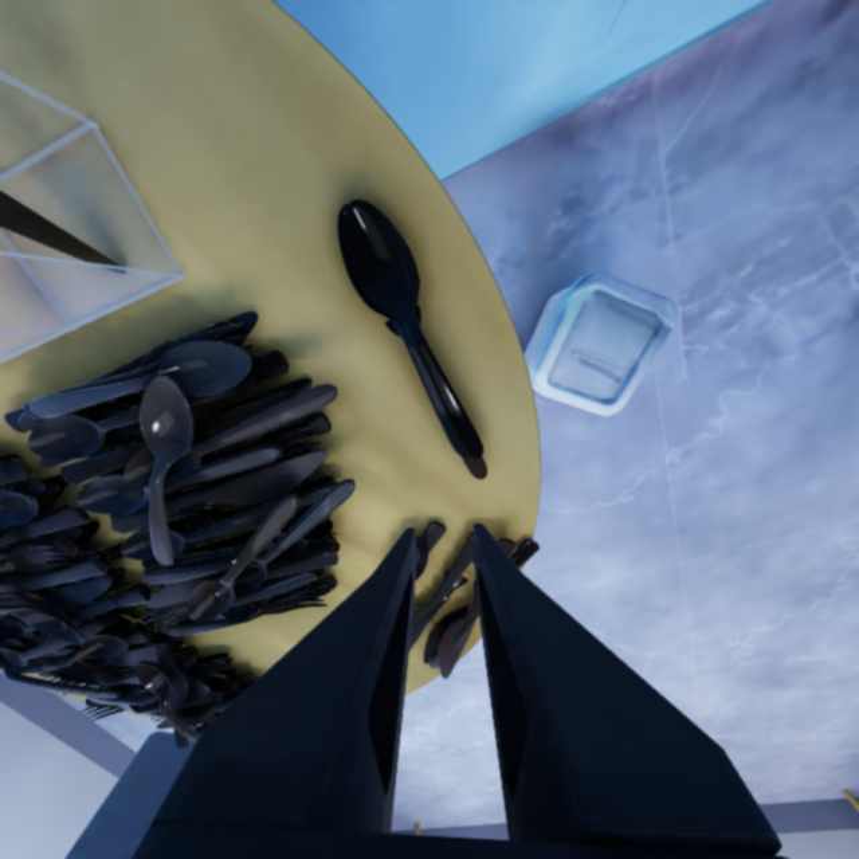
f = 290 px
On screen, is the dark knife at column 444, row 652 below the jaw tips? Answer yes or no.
Yes.
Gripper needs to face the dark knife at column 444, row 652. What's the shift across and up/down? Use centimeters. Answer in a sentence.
In the plane at right angles to the fingers, the tool must move to align with the dark knife at column 444, row 652 by 0.5 centimeters to the right and 18.8 centimeters down.
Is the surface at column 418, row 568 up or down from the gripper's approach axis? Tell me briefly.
Move the gripper down.
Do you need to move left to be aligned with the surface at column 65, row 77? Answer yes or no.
Yes
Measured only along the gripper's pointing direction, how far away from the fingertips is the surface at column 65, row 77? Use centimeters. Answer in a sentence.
The surface at column 65, row 77 lies ahead of the gripper tips, along the gripper axis, by 8.2 centimeters.
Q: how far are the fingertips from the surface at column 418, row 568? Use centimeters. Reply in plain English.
Straight-line range from the fingertips to the surface at column 418, row 568: 12.1 centimeters.
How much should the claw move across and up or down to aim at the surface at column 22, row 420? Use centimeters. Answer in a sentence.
To center the surface at column 22, row 420 on the tool axis, the gripper moves 25.4 centimeters to the left and 1.7 centimeters up.
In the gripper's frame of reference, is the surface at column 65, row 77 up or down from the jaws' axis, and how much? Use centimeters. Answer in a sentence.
In the gripper frame, the vertical correction needed to align with the surface at column 65, row 77 is 16.8 centimeters up.
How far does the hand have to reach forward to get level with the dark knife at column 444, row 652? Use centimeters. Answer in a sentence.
Along where the gripper points, the separation between its tips and the dark knife at column 444, row 652 is 6.1 centimeters.
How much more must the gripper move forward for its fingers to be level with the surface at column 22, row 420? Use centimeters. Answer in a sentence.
The axial distance from the jaws to the surface at column 22, row 420 is 6.7 centimeters.
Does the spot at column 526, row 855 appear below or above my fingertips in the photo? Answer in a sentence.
In the photo, the spot at column 526, row 855 is below the fingertips.
